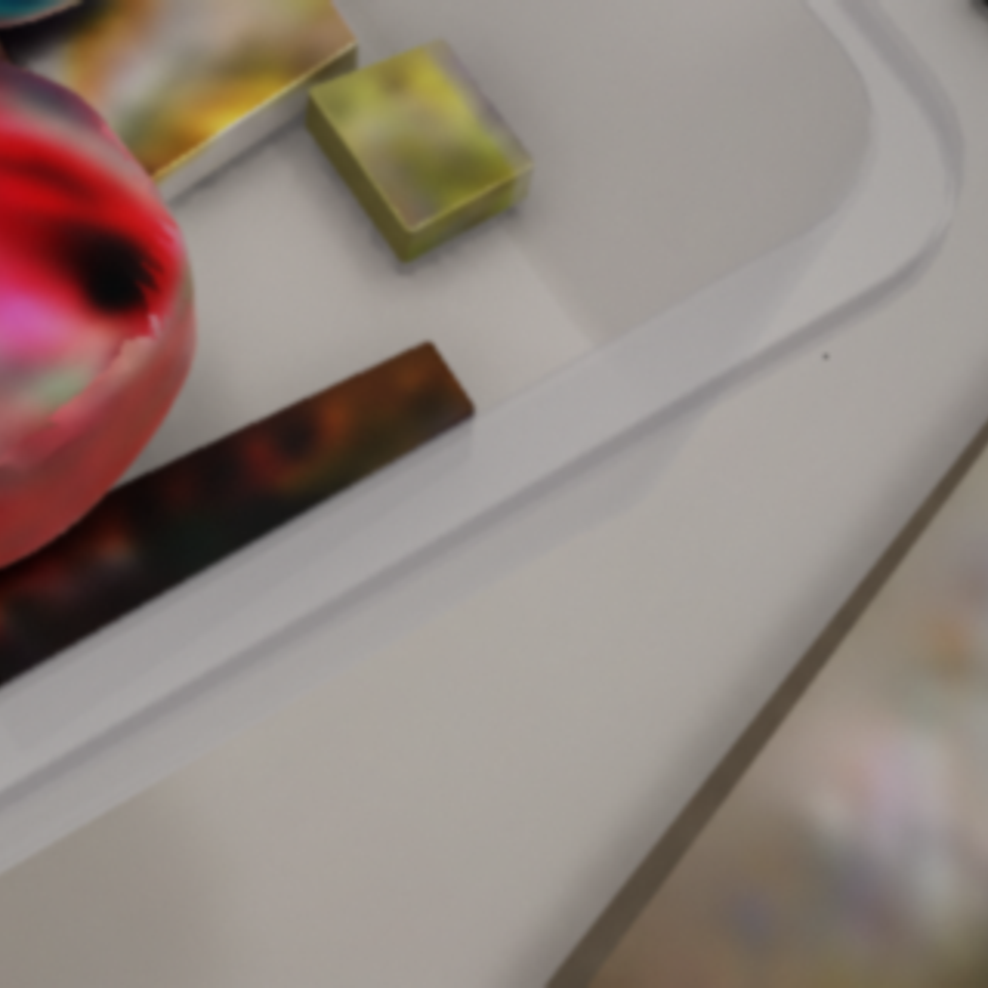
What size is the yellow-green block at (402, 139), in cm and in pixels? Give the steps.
Actual size ≈ 3.2 cm
Edge pixels: (354, 71), (466, 231)
Size in the image = √((466 − 354)² + (231 − 71)²) = 195 px
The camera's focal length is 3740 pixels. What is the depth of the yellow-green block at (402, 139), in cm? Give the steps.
Depth = focal length × actual size ÷ size in the image = 3740 × 3.2 ÷ 195 = 61.4 cm
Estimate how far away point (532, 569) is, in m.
0.586
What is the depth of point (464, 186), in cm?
59.9
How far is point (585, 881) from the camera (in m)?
0.564
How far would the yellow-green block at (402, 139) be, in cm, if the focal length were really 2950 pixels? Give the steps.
Depth = focal length × actual size ÷ size in the image = 2950 × 3.2 ÷ 195 = 48.4 cm
